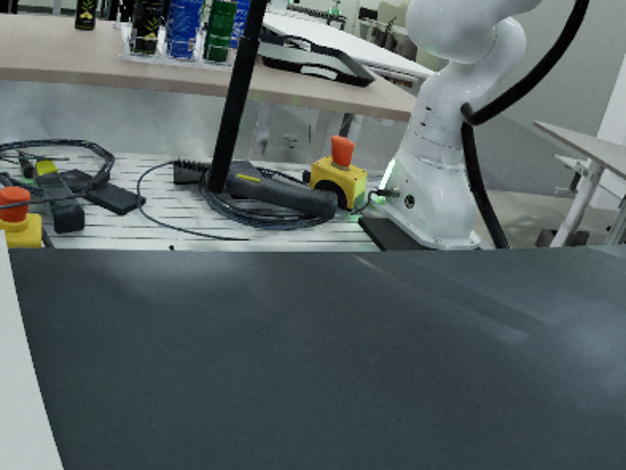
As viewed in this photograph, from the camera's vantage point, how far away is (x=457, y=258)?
2.061ft

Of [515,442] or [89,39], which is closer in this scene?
[515,442]

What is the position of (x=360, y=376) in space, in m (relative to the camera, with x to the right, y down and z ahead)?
(0.040, 0.113, 0.397)

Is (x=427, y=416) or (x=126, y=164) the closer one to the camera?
(x=427, y=416)

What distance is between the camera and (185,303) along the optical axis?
0.416 m

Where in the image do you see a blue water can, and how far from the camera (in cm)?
(188,27), 88.9 cm

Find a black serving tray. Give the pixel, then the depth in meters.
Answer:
(269,50), 1.296 meters

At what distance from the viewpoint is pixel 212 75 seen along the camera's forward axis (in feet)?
3.005

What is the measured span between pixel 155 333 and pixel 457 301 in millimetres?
323

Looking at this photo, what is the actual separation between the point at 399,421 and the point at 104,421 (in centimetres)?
21.1

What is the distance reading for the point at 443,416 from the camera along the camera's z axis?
14.95 inches

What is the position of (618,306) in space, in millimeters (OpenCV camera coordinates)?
(437, 105, 632)

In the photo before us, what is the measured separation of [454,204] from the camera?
2.681ft

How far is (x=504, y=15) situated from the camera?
687mm

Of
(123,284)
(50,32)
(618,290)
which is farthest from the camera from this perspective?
(50,32)

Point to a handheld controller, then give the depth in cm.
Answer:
[314,204], 78.9 cm

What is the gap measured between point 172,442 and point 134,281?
0.170 metres

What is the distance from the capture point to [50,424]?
0.272m

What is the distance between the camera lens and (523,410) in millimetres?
407

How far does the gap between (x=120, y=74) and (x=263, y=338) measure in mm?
599
